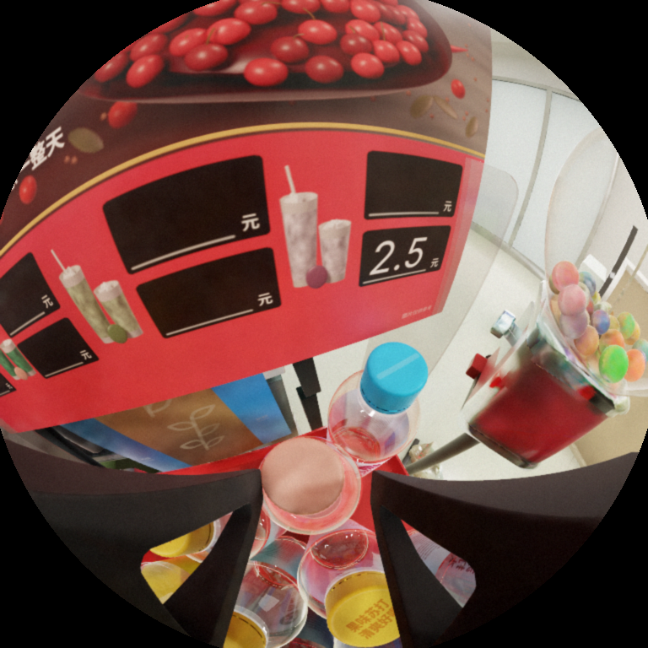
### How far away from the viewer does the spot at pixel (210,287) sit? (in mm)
It's 63 millimeters away.

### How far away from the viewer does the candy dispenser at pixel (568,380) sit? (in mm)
It's 127 millimeters away.

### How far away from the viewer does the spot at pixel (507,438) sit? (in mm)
It's 210 millimeters away.

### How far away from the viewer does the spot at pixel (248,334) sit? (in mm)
It's 80 millimeters away.

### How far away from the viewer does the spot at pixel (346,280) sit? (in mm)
It's 81 millimeters away.

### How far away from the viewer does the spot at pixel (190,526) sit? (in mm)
It's 25 millimeters away.

